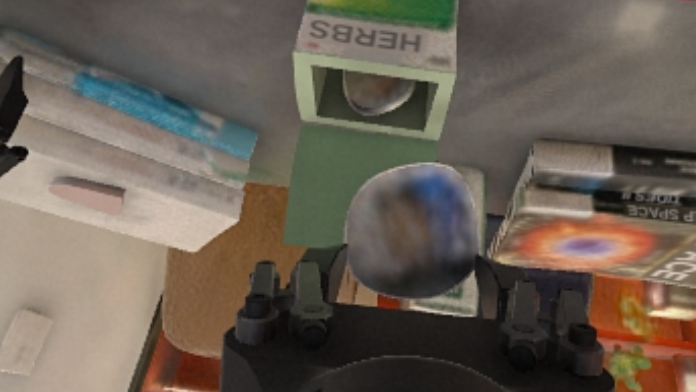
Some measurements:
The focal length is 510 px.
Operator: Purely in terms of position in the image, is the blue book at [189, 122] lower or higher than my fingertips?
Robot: higher
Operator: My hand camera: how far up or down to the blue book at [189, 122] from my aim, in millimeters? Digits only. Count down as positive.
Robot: -53
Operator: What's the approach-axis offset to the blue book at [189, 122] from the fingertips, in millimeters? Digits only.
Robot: 198
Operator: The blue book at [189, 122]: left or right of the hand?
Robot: left
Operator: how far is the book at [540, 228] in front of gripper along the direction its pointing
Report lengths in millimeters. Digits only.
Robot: 236
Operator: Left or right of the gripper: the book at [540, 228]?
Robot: right
